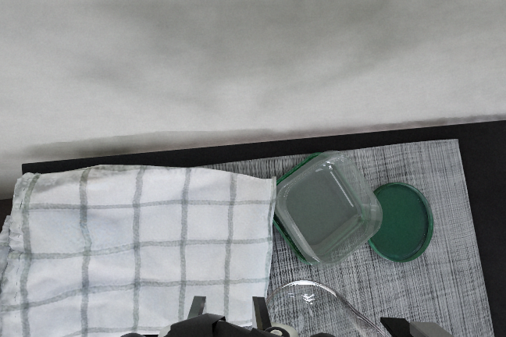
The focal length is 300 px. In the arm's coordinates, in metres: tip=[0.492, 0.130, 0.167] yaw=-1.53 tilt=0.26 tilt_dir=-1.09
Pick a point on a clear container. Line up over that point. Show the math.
Clear container: pixel (339, 200)
Where the gripper would land: (206, 274)
Gap right in the picture ≈ 0.137 m
Gap up in the picture ≈ 0.064 m
Picture right, in the arm's axes = (cos(yaw), sin(yaw)) = (cos(-1.53), sin(-1.53)) = (0.041, -0.999)
Picture up, in the arm's axes = (-sin(yaw), cos(yaw)) = (0.999, 0.041)
Move = gap right · picture right + gap up · picture up = 0.137 · (0.041, -0.999) + 0.064 · (0.999, 0.041) = (0.070, -0.134) m
Goal = tip + move = (0.492, 0.130) + (0.070, -0.134) = (0.562, -0.004) m
Distance to move = √(0.070² + (-0.134)²) = 0.151 m
Lined up to begin with (within 0.02 m)? 0.151 ≥ 0.02, so no
